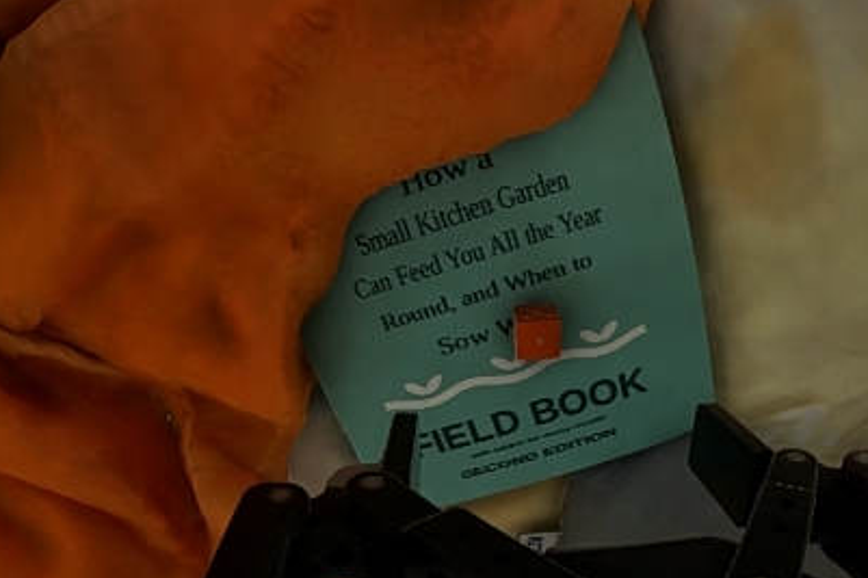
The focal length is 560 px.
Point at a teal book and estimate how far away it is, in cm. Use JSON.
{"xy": [462, 286], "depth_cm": 21.0}
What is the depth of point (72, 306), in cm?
17.9
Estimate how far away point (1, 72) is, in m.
0.133
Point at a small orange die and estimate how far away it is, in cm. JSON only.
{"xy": [542, 338], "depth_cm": 20.0}
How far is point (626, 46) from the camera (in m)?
0.179
